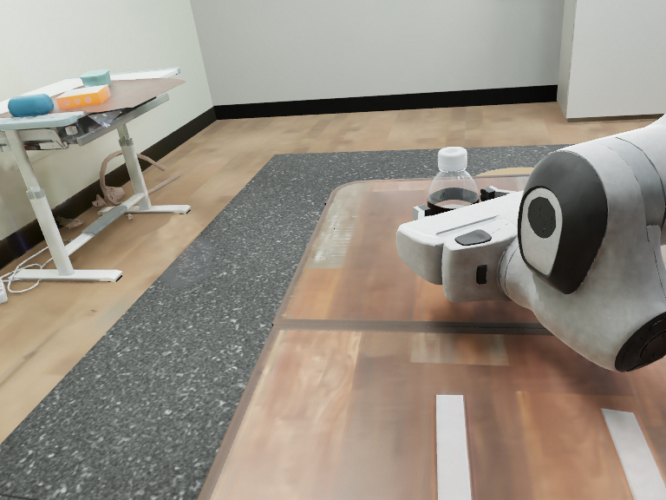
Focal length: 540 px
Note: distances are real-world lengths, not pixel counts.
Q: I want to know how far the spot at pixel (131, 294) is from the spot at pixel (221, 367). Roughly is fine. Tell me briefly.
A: Best guess: 2 feet.
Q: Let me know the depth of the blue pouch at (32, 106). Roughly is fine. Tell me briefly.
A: About 6 feet.
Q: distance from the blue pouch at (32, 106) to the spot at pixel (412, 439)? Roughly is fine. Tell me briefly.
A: 6 feet or so.
